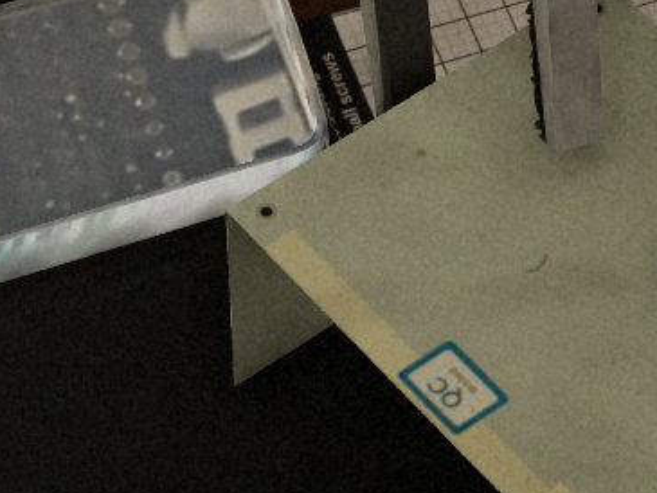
Question: What's the camera depth reading for the translucent bit case at column 152, row 134, in m? A rough figure will do. Digits only.
Answer: 1.3

Question: What's the camera depth reading for point column 27, row 342, in m? A rough figure will do. Digits only.
Answer: 1.2

Question: What's the camera depth reading for point column 89, row 265, in m? A rough figure will do. Digits only.
Answer: 1.3

Question: What's the camera depth reading for point column 319, row 425, in m? A rough figure will do. Digits only.
Answer: 1.2

Question: What's the camera depth reading for point column 362, row 96, in m? A rough figure will do. Digits only.
Answer: 1.3

Question: What's the camera depth reading for point column 90, row 335, in m? A rough figure will do. Digits only.
Answer: 1.2

